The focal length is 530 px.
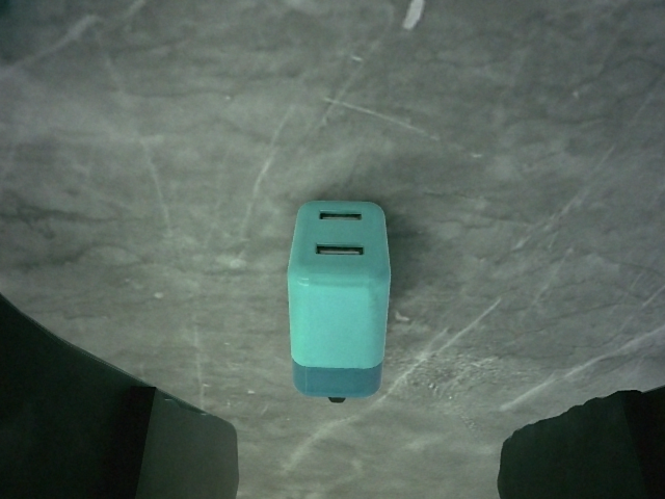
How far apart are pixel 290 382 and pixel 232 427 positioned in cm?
12.2

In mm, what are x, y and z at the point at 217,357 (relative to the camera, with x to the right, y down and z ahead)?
(-44, 42, 205)

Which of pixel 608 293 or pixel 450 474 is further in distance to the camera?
pixel 450 474

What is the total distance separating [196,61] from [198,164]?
3.1 cm

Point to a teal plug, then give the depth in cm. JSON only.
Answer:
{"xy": [350, 304], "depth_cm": 13.5}

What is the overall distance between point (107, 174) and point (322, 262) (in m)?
0.077

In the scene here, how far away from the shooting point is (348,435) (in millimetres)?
228

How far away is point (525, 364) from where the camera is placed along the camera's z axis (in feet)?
0.663

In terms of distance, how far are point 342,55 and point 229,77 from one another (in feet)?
0.104

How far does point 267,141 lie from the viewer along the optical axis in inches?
6.15

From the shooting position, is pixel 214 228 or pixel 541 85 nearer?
pixel 541 85

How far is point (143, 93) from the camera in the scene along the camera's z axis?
149mm

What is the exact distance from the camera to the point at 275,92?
14.8 centimetres

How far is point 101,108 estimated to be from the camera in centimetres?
15.2

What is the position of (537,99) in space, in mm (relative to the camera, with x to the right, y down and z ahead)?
(57, -42, 147)

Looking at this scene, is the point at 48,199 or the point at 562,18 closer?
the point at 562,18

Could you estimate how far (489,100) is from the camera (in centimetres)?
14.7

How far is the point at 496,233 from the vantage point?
6.73 inches
